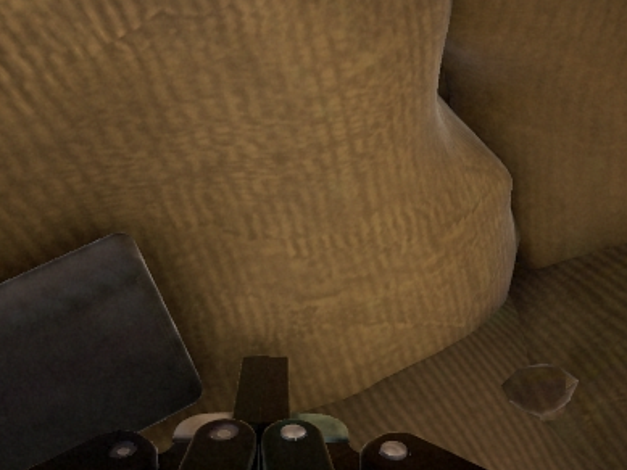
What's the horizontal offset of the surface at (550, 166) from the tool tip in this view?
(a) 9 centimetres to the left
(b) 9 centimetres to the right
(b) 9 centimetres to the right
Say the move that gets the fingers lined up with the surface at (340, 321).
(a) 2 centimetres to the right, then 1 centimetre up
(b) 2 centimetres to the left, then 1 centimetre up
(a) 2 centimetres to the right, then 1 centimetre up
